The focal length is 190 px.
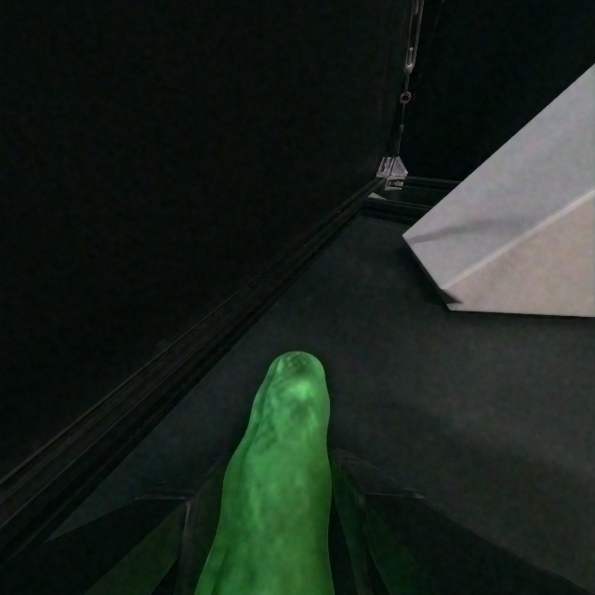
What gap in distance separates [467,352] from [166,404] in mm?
154

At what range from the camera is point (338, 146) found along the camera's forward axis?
0.190 m

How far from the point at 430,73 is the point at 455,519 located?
0.473 m

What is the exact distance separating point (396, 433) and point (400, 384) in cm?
2.2

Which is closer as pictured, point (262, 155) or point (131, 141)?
point (131, 141)

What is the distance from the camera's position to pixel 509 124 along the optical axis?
0.281m

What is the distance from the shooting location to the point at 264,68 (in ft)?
0.307

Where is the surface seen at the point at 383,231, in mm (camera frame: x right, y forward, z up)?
(100, 223, 78)

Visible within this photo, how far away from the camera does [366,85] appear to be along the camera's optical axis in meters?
0.196

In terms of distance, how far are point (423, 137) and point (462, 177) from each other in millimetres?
102

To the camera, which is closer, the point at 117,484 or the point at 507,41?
the point at 117,484

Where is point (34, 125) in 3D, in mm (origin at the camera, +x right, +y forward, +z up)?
(-65, 47, 42)

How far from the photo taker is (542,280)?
10.3 cm

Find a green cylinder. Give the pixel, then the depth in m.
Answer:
[274,498], 0.043 m

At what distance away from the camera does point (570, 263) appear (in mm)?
96

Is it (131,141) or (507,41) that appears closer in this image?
(131,141)

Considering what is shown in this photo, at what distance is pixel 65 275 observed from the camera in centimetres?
6.0

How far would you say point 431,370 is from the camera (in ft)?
0.325
